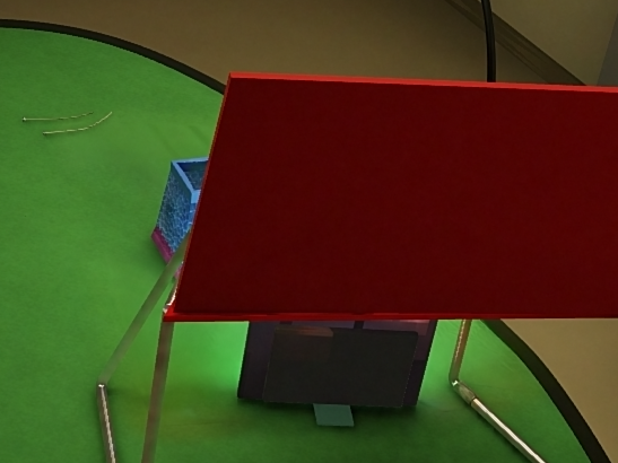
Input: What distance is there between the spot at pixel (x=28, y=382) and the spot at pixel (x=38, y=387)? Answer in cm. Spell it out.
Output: Two centimetres.
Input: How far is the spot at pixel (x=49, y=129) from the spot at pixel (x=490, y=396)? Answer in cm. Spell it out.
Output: Ninety-four centimetres.
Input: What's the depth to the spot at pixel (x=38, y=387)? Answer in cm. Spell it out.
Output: Two hundred forty-seven centimetres.
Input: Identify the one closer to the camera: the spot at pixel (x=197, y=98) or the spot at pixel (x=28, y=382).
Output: The spot at pixel (x=28, y=382).
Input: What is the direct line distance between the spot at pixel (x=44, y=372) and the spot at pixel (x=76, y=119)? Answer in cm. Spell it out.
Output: Seventy centimetres.
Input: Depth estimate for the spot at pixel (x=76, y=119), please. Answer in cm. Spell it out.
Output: Three hundred eight centimetres.
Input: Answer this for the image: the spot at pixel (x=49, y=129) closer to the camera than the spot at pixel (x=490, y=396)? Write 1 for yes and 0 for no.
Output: 0
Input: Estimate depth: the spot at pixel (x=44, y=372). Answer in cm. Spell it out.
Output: Two hundred fifty centimetres.
